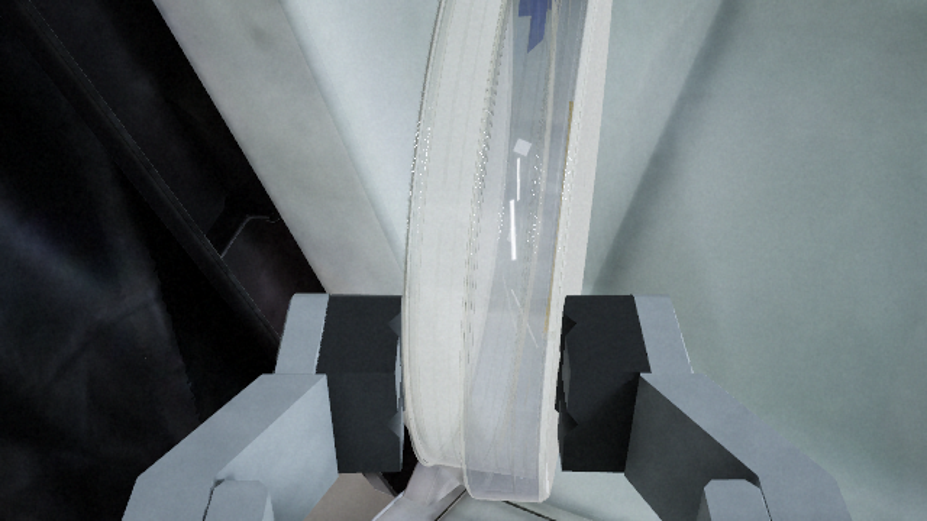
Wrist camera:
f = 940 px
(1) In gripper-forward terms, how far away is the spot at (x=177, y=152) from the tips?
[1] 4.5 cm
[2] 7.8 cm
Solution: 2
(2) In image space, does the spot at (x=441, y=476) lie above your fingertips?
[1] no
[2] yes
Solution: 1
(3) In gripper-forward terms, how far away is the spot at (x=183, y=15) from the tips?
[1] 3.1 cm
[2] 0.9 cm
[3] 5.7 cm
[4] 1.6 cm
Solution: 3
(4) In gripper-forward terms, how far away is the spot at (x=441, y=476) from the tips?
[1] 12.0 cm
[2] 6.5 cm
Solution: 1
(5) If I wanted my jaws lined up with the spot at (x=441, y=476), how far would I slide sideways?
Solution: 1.0 cm left.
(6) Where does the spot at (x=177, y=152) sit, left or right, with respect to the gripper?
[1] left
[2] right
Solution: 1
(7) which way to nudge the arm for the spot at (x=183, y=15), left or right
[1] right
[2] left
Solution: 2
